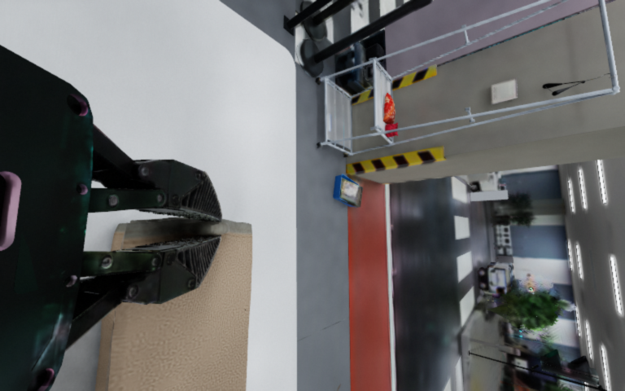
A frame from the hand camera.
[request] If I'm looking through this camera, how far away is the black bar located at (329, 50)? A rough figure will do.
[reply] 1.9 m
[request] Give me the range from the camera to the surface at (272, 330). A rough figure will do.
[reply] 0.5 m
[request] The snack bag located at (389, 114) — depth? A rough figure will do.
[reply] 1.8 m
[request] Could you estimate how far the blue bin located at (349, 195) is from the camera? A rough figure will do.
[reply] 2.1 m
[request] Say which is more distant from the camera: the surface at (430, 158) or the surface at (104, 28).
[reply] the surface at (430, 158)
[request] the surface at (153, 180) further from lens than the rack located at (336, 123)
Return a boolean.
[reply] false
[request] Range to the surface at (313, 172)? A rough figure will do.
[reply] 1.9 m
